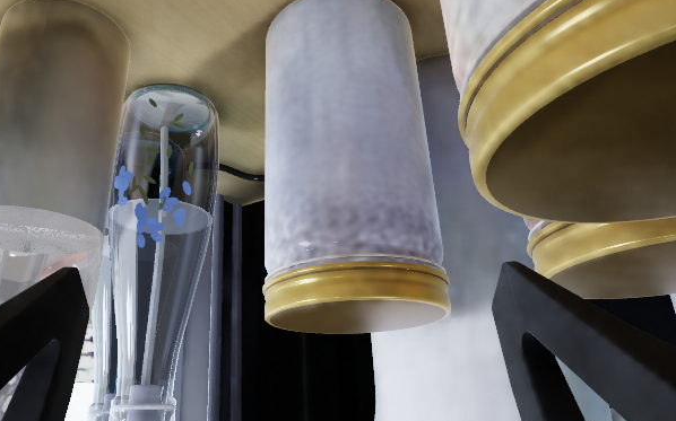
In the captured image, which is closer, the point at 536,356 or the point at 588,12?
the point at 588,12

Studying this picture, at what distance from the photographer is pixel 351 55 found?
266 millimetres

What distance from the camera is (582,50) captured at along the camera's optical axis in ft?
0.273

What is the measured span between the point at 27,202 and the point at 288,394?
0.449 meters

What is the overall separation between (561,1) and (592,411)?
25.6 centimetres

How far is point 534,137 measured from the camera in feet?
0.329

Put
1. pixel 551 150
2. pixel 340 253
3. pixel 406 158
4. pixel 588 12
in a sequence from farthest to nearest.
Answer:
pixel 406 158, pixel 340 253, pixel 551 150, pixel 588 12

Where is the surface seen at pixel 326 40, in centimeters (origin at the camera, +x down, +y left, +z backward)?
(-8.9, 0.7, -27.0)

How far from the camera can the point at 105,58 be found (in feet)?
0.921

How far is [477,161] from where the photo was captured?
111 millimetres

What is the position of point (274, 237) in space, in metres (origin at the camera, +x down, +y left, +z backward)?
(0.012, 0.031, -0.251)

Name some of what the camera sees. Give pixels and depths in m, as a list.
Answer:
- clear pump bottle (143,200): 0.316 m
- pale lilac jar (317,200): 0.240 m

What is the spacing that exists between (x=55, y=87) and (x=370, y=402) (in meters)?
0.648

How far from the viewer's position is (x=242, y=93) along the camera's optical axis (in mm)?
374

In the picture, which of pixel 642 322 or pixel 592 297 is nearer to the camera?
pixel 592 297

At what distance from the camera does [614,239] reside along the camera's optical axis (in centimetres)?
17.3

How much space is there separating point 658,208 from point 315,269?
129 millimetres

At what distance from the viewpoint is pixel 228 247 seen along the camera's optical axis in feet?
1.768
